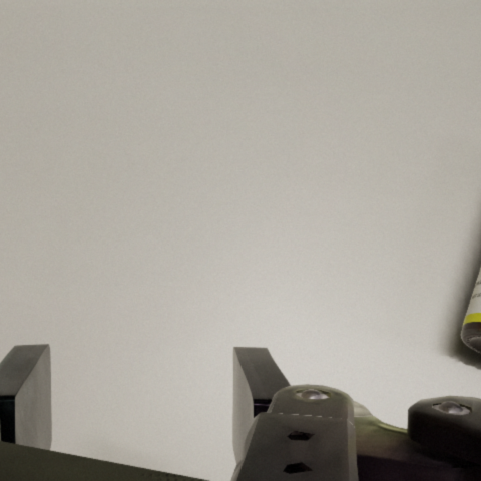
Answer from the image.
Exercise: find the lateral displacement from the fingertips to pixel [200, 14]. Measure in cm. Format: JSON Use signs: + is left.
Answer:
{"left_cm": -2.1}
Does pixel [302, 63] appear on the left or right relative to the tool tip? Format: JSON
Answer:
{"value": "right"}
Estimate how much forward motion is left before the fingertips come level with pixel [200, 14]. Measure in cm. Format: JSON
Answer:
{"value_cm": 16.6}
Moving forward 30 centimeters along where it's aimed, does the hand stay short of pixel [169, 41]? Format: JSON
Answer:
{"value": false}
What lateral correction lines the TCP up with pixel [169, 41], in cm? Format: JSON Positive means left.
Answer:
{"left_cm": -0.8}
